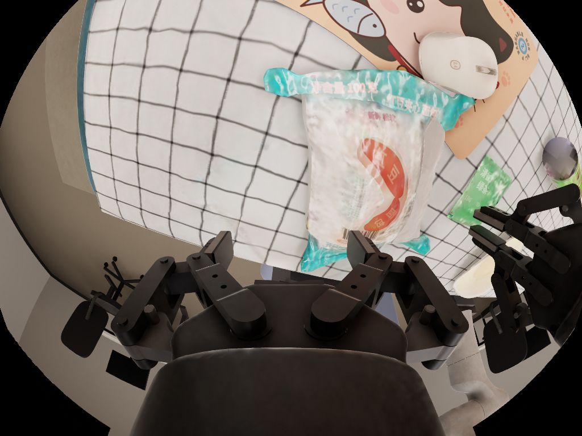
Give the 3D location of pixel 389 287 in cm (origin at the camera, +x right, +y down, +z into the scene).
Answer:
(5.4, 3.8, 10.2)

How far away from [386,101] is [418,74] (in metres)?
0.050

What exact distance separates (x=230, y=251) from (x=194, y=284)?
45mm

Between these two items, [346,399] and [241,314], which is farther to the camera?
[241,314]

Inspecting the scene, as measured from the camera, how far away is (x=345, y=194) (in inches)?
6.89

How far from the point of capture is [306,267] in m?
0.264

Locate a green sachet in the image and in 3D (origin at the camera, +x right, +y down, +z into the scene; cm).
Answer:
[491,181], at (26.1, -4.7, 18.1)

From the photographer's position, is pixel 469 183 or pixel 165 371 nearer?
pixel 165 371

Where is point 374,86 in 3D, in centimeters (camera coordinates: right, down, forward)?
(6.2, -9.9, 12.7)

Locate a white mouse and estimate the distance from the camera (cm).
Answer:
(460,72), 9.6 cm

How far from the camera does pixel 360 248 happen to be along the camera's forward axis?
121mm

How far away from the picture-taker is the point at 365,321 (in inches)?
2.54

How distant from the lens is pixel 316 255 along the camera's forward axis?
254 millimetres

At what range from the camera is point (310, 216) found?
223 mm

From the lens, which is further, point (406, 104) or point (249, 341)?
point (406, 104)

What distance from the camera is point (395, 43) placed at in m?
0.113

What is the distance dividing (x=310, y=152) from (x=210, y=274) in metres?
0.139

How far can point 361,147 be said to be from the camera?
0.145 meters

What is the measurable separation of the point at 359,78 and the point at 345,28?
4.8 centimetres
